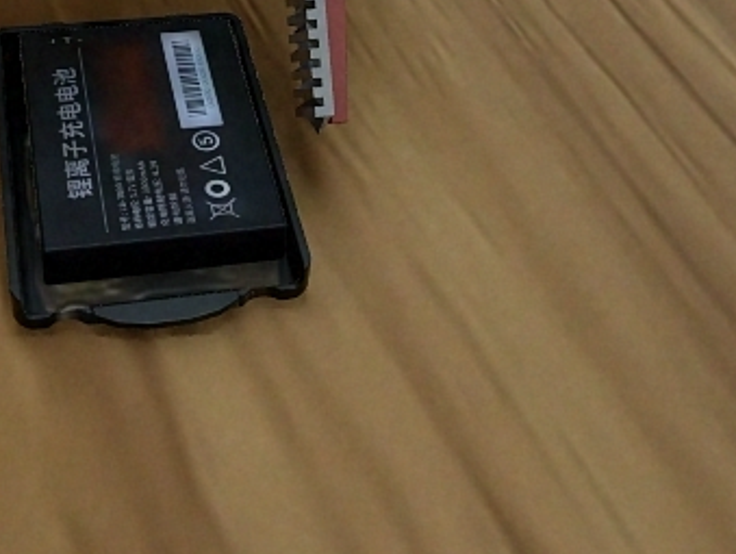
- Camera-to-black battery at 137,187 range? Use centimeters. Just the number.
= 26
- In this picture, how far from the camera is point 83,533? Use centimeters. Just the number.
= 23
- Does the camera see point 107,400 at a greater distance than point 283,96? Return a boolean.
= false
- Give me the depth of point 326,35. Use centimeters. Just the number.
= 27
- What is the distance between the camera and point 53,394? Use centimeters. Just the number.
= 24
- What's the z-distance of point 411,450 from the camera? Use centimeters. Just the number.
= 25
- How far off is point 326,515 from whoever took this picture? Use centimeters. Just the number.
= 23
